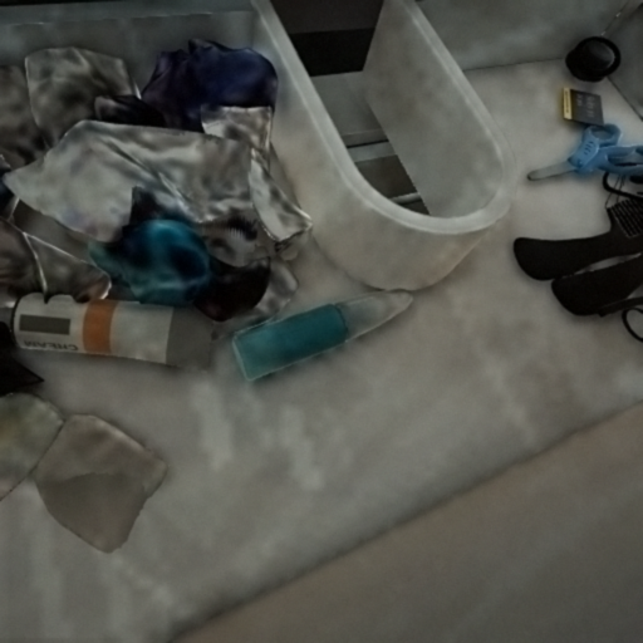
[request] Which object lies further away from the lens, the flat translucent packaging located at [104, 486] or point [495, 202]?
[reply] point [495, 202]
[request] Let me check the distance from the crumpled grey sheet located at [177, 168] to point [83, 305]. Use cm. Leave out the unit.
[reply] 8.5
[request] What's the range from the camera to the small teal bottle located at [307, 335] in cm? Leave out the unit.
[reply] 23.8
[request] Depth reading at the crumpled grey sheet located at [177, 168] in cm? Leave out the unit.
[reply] 20.7
